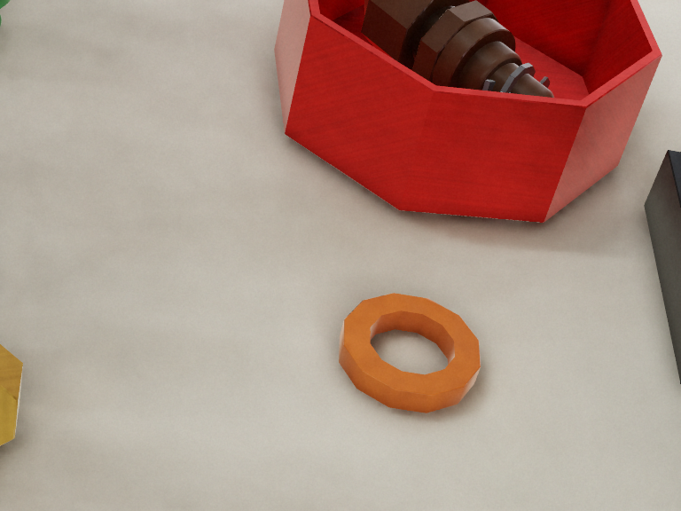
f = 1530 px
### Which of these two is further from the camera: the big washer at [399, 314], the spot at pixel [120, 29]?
The spot at pixel [120, 29].

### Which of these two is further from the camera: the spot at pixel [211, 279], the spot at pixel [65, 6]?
The spot at pixel [65, 6].

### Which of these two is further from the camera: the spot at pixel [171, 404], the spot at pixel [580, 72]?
The spot at pixel [580, 72].

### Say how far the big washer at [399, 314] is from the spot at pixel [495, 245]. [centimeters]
4.5cm.

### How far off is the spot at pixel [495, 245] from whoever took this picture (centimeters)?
38.2cm.

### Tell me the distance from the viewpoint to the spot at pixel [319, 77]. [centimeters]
38.0cm.

